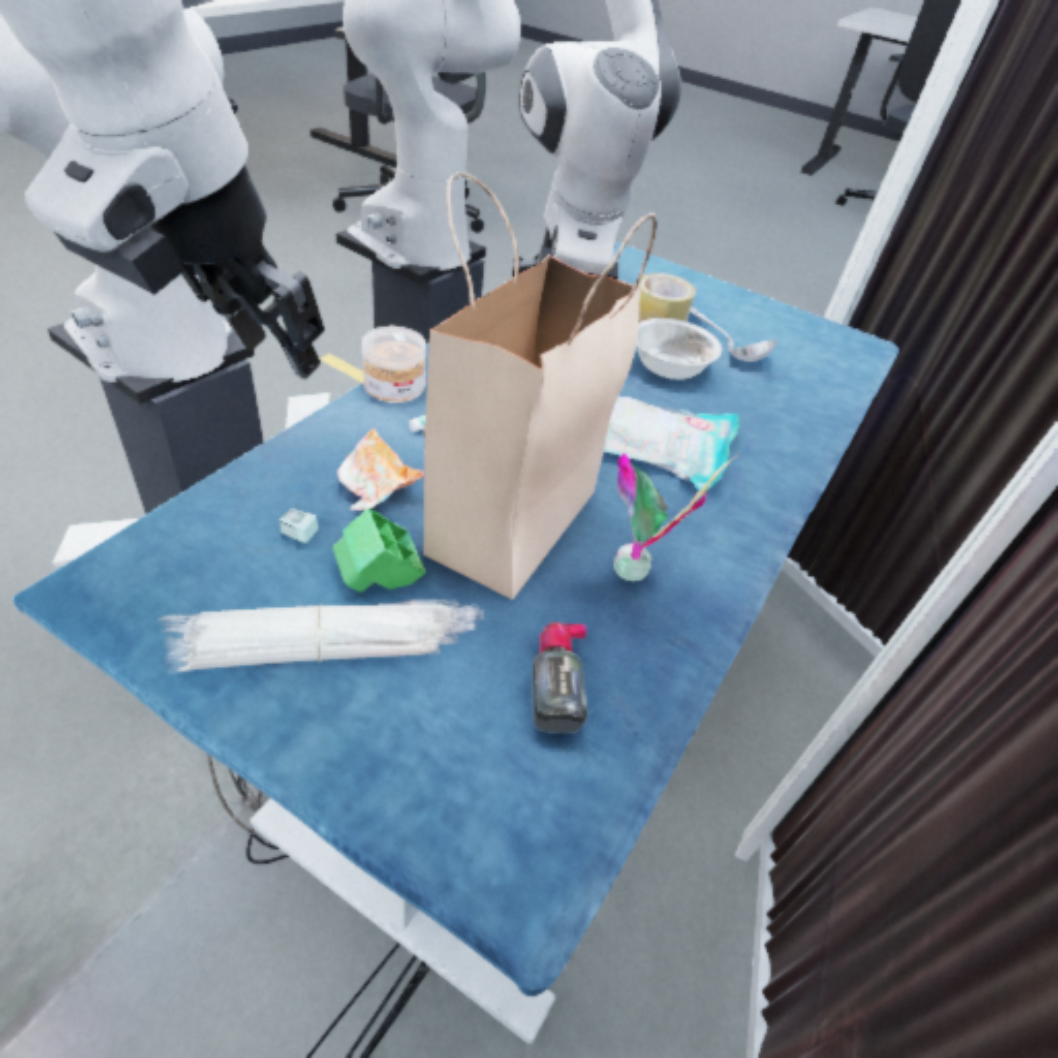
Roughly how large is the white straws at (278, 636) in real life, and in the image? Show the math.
Actual span ≈ 27.6 cm
Endpoints: (165, 644), (476, 622)
Span in pixels = √((476 - 165)² + (644 - 622)²) = 312 px
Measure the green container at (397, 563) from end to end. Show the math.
Actual span ≈ 7.9 cm
Endpoints: (358, 516), (390, 588)
Span in pixels = √((390 - 358)² + (588 - 516)²) = 79 px
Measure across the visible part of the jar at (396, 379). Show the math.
Actual span ≈ 7.9 cm
Endpoints: (363, 378), (425, 380)
Span in pixels = √((425 - 363)² + (380 - 378)²) = 62 px
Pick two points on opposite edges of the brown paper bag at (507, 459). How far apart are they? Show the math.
Actual span ≈ 33.1 cm
Endpoints: (486, 586), (542, 260)
Span in pixels = √((542 - 486)² + (586 - 260)²) = 331 px
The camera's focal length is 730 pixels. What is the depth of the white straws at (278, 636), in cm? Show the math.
Distance from the camera = focal length × actual span / span in pixels = 730 × 27.6 / 312 = 64.6 cm
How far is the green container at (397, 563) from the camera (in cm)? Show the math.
Distance from the camera = focal length × actual span / span in pixels = 730 × 7.9 / 79 = 73.0 cm
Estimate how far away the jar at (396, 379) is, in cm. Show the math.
Distance from the camera = focal length × actual span / span in pixels = 730 × 7.9 / 62 = 93.0 cm
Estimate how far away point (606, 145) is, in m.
0.726
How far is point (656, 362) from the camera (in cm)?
106.4
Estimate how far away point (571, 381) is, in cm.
63.5
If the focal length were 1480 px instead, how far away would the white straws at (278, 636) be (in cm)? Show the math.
Distance from the camera = focal length × actual span / span in pixels = 1480 × 27.6 / 312 = 130.9 cm
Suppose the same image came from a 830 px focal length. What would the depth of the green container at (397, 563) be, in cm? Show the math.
Distance from the camera = focal length × actual span / span in pixels = 830 × 7.9 / 79 = 83.0 cm
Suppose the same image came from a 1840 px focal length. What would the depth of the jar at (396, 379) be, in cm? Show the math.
Distance from the camera = focal length × actual span / span in pixels = 1840 × 7.9 / 62 = 234.5 cm
